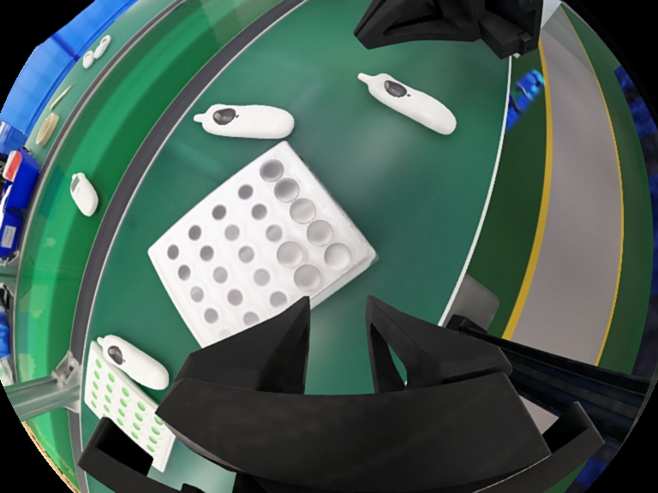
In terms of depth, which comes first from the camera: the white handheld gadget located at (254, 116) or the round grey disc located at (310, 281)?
round grey disc
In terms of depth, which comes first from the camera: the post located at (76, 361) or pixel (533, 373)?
post located at (76, 361)
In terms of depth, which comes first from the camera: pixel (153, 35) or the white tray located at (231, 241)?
white tray located at (231, 241)
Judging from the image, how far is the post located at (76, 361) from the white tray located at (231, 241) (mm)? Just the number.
333
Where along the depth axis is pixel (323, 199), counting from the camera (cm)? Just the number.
18.3
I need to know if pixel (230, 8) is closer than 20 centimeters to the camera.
no
